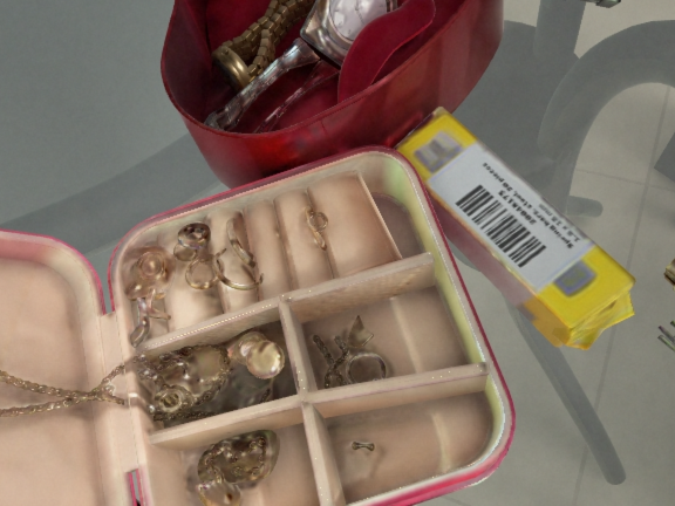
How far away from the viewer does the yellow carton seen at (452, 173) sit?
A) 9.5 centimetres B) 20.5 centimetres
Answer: B
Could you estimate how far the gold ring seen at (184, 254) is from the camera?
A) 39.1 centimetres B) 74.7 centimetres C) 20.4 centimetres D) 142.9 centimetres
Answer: C
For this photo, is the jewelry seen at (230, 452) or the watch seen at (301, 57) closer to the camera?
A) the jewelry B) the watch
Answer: A
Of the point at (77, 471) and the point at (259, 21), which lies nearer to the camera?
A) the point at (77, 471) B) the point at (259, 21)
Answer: A
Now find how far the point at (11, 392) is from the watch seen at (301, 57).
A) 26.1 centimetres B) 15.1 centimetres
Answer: B
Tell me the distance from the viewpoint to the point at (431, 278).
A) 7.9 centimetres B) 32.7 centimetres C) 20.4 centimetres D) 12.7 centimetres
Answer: C
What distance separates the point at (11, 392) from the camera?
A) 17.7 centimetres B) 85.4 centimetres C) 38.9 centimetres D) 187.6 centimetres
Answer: A
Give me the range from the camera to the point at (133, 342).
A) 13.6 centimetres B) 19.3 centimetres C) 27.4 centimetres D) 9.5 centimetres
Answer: B
